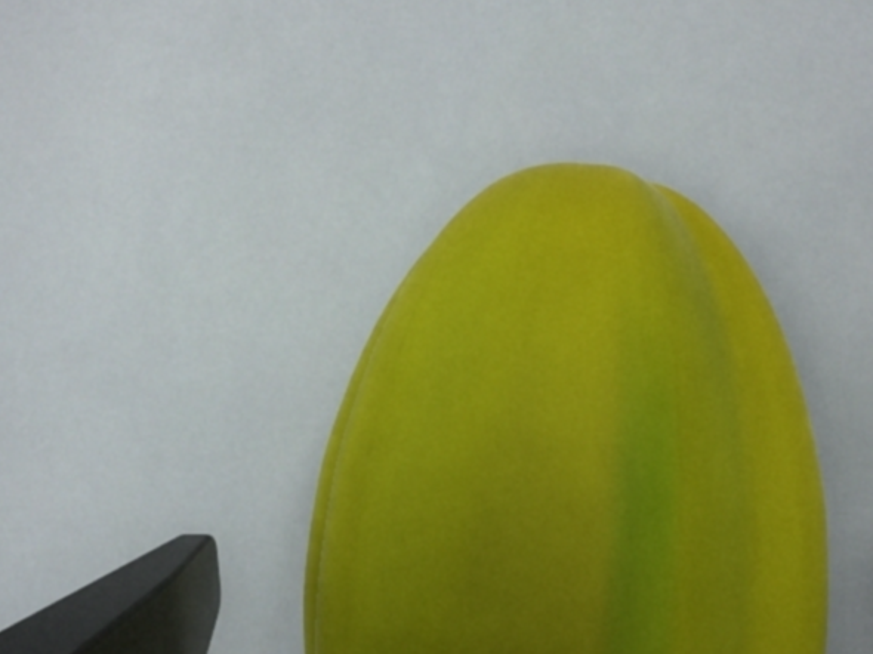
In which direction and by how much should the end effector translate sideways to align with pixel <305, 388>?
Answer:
Seen from the wrist camera, pixel <305, 388> is offset from the fingertips by 43 millimeters to the left.
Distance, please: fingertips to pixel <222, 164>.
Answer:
The separation between the fingertips and pixel <222, 164> measures 120 millimeters.
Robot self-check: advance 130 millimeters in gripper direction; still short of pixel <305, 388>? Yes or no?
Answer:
No.
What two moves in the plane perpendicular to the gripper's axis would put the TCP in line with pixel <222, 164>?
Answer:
In the gripper's own frame, pointing the fingers straight at pixel <222, 164> calls for a shift of 65 millimeters to the left and 43 millimeters up.
